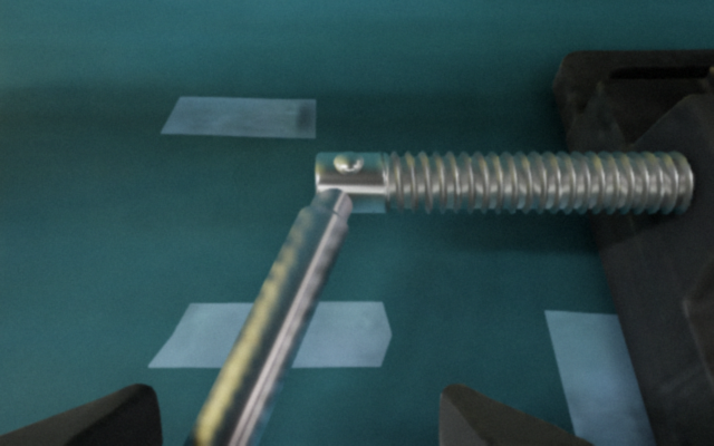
hey which is further back, pixel 565,38 or the grey drill press vise at 668,316
(1) pixel 565,38 (2) the grey drill press vise at 668,316
1
For this photo, is pixel 565,195 or pixel 606,230 closer to the camera?
(1) pixel 565,195 (2) pixel 606,230
1
how far away is pixel 560,5 from the camera in this shot
(1) 2.4 inches (2) 9.0 inches (3) 4.7 inches
2
Distance of pixel 357,442 from the lens?
(1) 2.9 inches (2) 5.3 inches
2
need distance the grey drill press vise at 668,316 to pixel 560,5
(1) 14.2 inches (2) 3.7 inches (3) 5.8 inches (4) 9.1 inches
3
How much distance separates the camera from pixel 114,343?
(1) 9.8 inches (2) 5.8 inches (3) 3.4 inches
2
